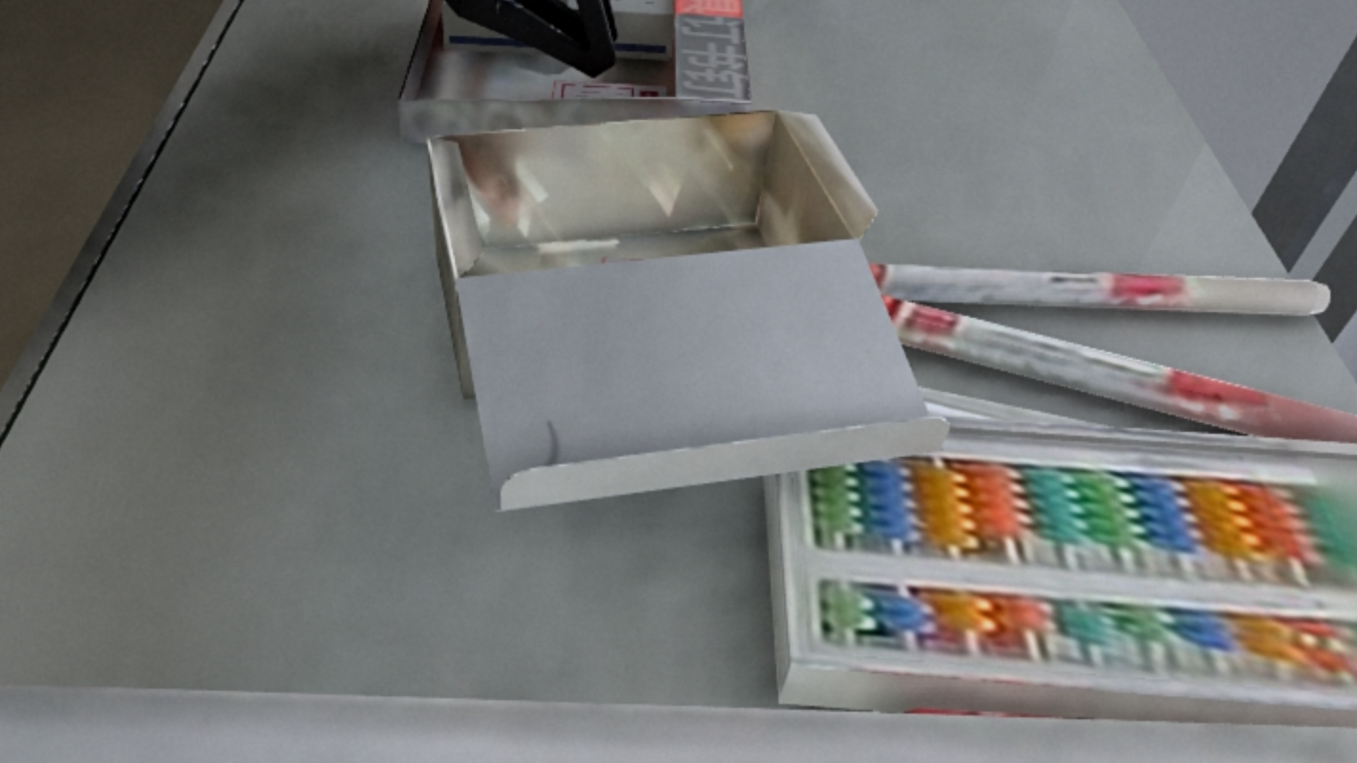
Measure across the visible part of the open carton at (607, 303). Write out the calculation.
Real size ~ 14.2 cm
Opposite edges: (449, 325), (869, 268)
Size in pixels = sqrt((869 - 449)**2 + (325 - 268)**2) = 424 px
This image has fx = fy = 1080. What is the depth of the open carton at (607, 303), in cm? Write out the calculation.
Depth = focal length * real size / size in pixels = 1080 * 14.2 / 424 = 36.2 cm
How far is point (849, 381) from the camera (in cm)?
33.9
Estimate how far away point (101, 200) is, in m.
1.952
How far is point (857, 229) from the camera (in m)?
0.375
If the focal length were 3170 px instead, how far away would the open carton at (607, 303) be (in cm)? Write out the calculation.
Depth = focal length * real size / size in pixels = 3170 * 14.2 / 424 = 106.2 cm
